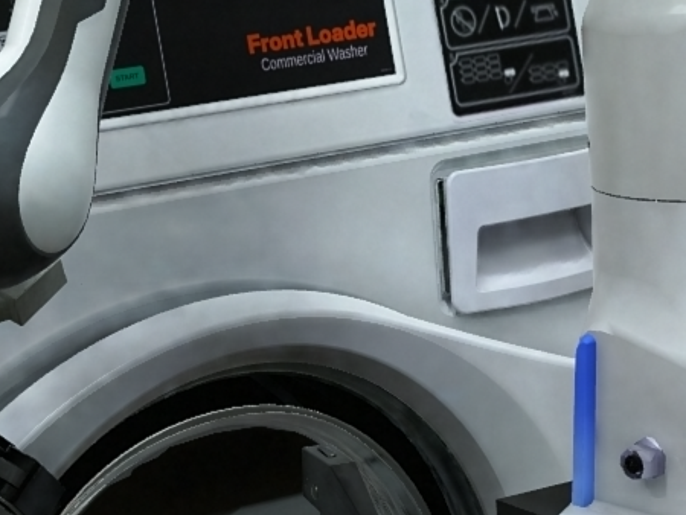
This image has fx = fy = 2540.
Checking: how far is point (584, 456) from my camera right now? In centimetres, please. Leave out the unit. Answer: 106
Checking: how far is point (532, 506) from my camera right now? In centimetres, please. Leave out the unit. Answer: 109
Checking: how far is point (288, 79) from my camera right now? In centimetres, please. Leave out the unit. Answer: 157
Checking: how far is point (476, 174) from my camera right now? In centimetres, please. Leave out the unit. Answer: 163
